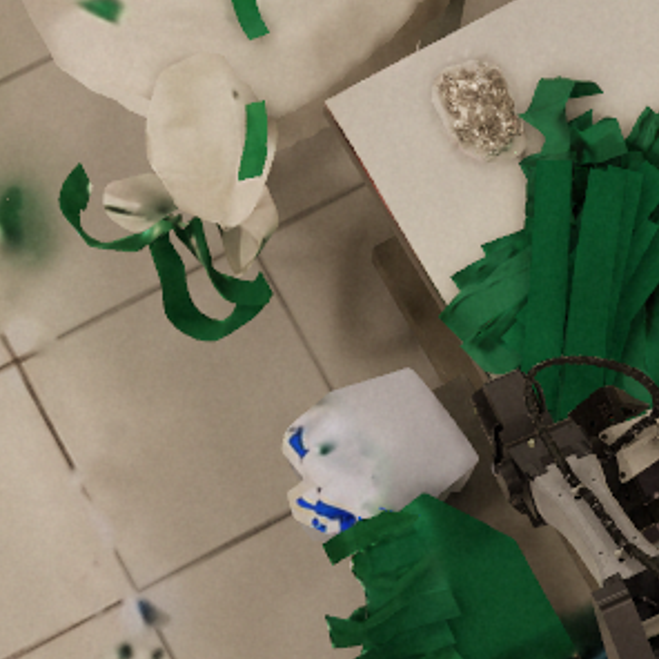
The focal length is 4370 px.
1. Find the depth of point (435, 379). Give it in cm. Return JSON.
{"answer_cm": 502}
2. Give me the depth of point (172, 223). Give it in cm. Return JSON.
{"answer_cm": 452}
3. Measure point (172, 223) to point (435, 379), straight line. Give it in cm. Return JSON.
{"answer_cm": 60}
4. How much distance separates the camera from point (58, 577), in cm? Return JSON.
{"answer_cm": 495}
